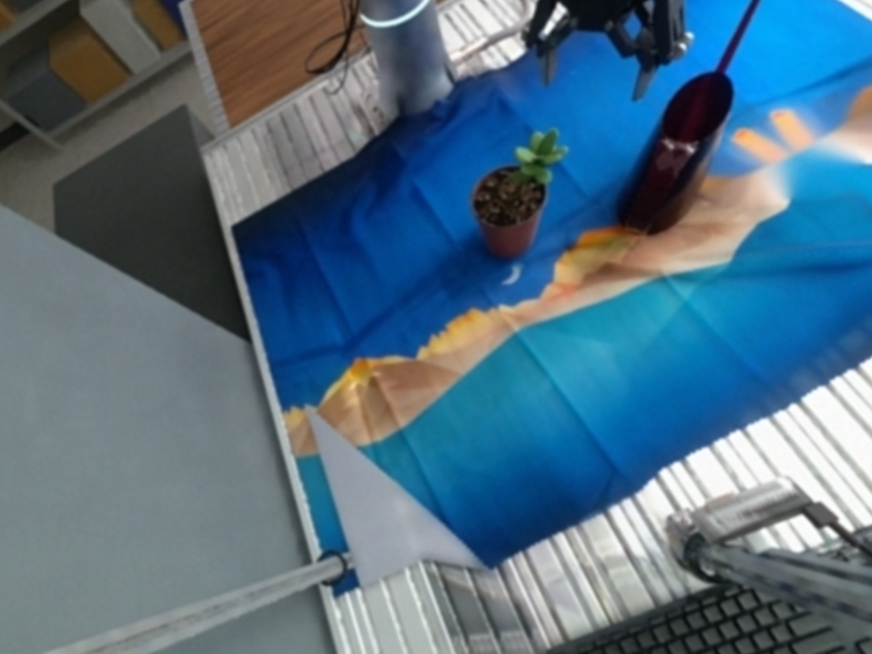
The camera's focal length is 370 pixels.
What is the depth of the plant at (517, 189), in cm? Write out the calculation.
Physical size: about 10.4 cm
Endpoints: (482, 176), (545, 200)
Size in pixels = sqrt((545 - 482)^2 + (200 - 176)^2) = 67 px
Depth = focal length * physical size / size in pixels = 370 * 10.4 / 67 = 57.4 cm
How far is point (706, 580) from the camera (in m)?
0.409
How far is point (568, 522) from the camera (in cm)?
49.9
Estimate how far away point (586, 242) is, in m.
0.605
